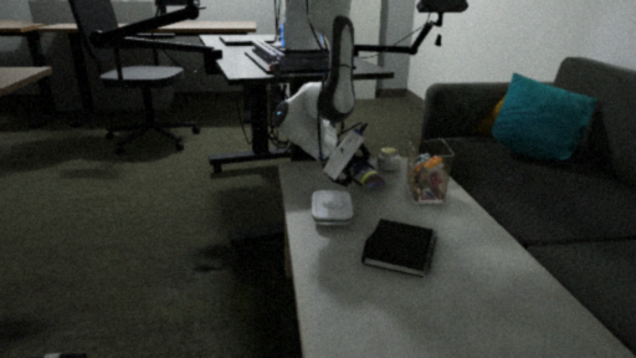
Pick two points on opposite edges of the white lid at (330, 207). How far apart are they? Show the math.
True size ≈ 10.6 cm
Opposite edges: (312, 207), (352, 207)
Size in the image = 352 - 312 = 40 px
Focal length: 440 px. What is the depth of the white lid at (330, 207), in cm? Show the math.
Depth = focal length · true size / size in the image = 440 · 10.6 / 40 = 116.6 cm
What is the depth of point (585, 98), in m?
1.611
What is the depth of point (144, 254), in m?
1.786
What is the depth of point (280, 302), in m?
1.522
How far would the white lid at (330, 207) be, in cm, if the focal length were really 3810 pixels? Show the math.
Depth = focal length · true size / size in the image = 3810 · 10.6 / 40 = 1009.6 cm
